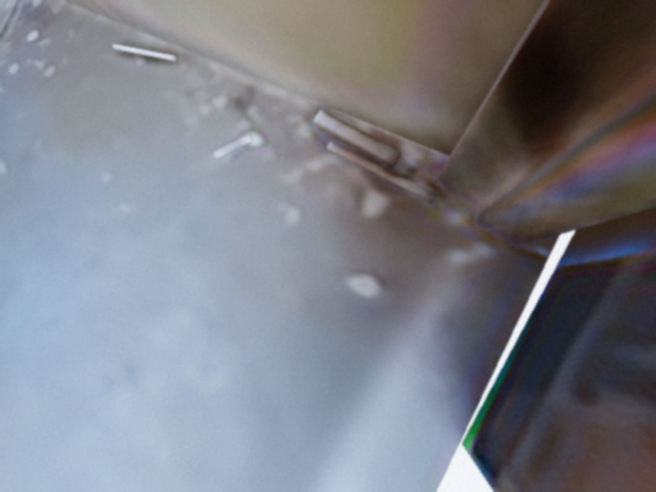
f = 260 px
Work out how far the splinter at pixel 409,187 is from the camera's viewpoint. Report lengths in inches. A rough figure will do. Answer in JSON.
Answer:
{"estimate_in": 10}
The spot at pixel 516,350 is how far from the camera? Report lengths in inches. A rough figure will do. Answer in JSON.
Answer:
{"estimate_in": 9}
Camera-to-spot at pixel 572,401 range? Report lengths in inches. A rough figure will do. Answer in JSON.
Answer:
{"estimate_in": 6}
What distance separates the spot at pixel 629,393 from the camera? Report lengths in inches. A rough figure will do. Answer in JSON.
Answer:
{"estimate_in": 5}
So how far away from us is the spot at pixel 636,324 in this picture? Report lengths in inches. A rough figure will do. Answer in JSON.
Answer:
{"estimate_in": 6}
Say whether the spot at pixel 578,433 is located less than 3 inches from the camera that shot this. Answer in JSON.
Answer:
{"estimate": false}
